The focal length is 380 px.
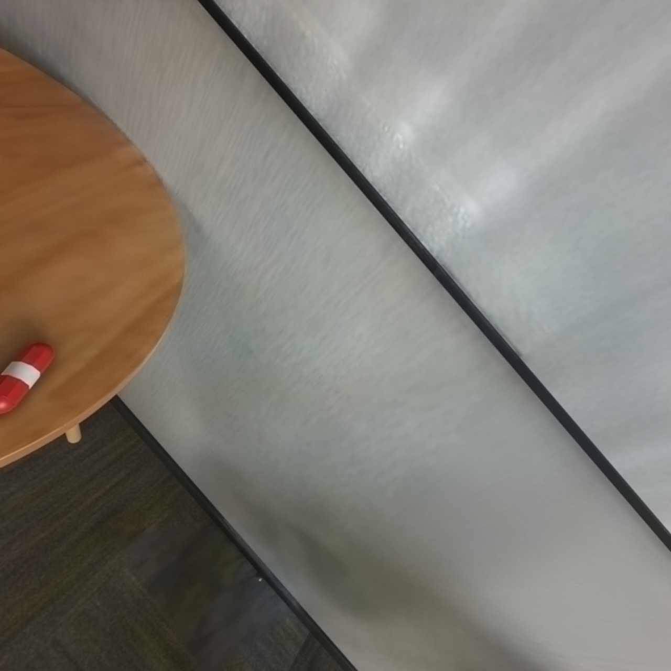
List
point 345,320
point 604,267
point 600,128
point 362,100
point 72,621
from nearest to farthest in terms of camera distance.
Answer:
point 600,128 < point 604,267 < point 362,100 < point 345,320 < point 72,621

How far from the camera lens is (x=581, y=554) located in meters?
0.48

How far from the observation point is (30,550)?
835 mm

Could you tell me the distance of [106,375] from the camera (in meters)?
0.38

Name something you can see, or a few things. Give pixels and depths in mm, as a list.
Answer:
- red rounded cylinder (26, 369): 325 mm

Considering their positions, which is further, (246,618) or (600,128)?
(246,618)

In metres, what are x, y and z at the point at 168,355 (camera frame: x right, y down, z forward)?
(-0.355, 0.043, 0.794)

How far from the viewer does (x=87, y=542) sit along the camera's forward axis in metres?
0.90

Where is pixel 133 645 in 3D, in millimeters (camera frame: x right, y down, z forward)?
(-459, 705, 855)

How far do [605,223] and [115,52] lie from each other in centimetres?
61.4

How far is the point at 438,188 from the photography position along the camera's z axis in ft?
1.12

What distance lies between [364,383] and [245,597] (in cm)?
85.8

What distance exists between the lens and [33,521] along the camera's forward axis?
0.86 m

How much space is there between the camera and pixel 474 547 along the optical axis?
0.57 meters

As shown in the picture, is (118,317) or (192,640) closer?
(118,317)

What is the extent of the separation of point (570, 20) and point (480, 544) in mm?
612

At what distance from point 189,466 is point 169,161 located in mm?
781

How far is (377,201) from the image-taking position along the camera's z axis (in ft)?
1.22
